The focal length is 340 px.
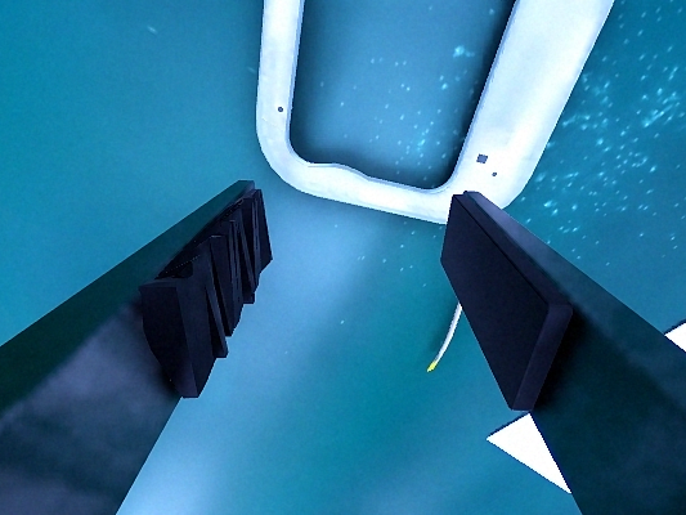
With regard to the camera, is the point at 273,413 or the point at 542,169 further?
the point at 273,413

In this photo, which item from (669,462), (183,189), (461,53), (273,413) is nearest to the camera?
(669,462)

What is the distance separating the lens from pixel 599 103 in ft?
0.34

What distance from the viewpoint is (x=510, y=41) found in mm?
90

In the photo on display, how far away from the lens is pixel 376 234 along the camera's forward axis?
13.3cm

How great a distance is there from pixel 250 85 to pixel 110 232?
83 millimetres

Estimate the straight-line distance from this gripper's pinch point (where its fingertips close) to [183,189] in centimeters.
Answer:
7.8

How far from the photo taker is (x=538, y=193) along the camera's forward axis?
0.12 m

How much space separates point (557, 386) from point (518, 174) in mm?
84

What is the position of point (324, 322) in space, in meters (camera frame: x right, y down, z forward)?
(-0.008, 0.030, 0.155)

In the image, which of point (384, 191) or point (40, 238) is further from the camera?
point (40, 238)

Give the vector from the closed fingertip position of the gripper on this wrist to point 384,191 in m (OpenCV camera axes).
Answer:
(0.010, -0.014, 0.027)

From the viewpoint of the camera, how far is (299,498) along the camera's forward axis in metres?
0.23

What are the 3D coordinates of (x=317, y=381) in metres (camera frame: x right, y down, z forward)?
(-0.013, 0.064, 0.174)

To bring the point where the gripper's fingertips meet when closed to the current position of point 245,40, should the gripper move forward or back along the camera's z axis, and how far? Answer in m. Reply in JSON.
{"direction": "forward", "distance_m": 0.018}

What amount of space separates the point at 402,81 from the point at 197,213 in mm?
79

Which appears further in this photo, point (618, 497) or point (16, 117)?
point (16, 117)

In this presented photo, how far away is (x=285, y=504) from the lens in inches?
9.18

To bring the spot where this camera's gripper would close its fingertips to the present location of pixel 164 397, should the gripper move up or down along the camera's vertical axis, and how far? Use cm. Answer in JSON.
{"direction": "down", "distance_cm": 2.7}

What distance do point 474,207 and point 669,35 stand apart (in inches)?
3.61

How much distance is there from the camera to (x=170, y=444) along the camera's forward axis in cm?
20.6

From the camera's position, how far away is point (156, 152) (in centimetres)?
12.3

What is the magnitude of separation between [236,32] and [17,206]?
0.359 feet

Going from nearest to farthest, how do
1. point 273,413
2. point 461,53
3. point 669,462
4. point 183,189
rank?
point 669,462, point 461,53, point 183,189, point 273,413

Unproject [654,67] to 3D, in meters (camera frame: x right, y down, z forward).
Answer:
(0.097, -0.059, 0.099)

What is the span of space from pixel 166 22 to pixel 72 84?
39 mm

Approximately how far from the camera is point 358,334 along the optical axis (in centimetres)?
15.7
